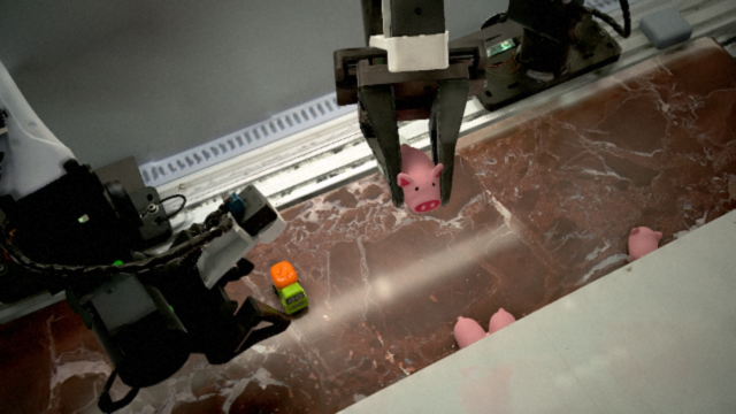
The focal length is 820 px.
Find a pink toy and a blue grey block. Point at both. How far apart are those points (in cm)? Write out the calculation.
Pink toy: pixel (416, 183), depth ≈ 53.6 cm
Blue grey block: pixel (671, 25), depth ≈ 106.5 cm
Difference in the image plane ≈ 42.4 cm
Depth difference = 106.5 − 53.6 = 52.9 cm
Straight-line distance = √(difference in the image plane² + depth difference²) = √(42.4² + 52.9²) = 67.8 cm
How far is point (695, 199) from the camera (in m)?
0.947
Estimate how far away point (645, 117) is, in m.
1.016
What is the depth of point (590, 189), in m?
0.960
